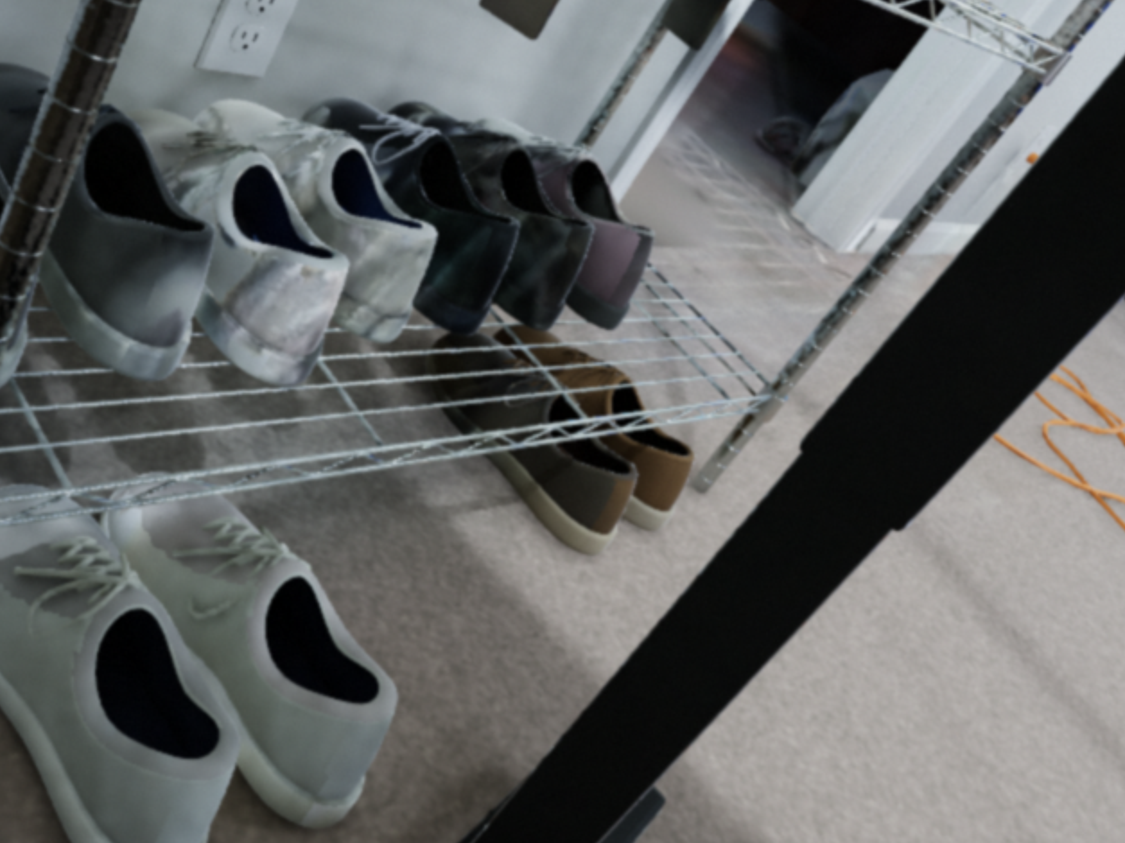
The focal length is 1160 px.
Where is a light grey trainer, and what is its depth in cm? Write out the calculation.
Pixel: (79, 646)
Edges: (21, 737), (184, 643)
Apparent size = √((184 − 21)² + (737 − 643)²) = 188 px
Real size ≈ 10.6 cm
Distance = focal length × real size ÷ apparent size = 1160 × 10.6 ÷ 188 = 65.4 cm
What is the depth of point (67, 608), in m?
0.670
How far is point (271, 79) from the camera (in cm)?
111.1
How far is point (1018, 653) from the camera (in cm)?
138.5
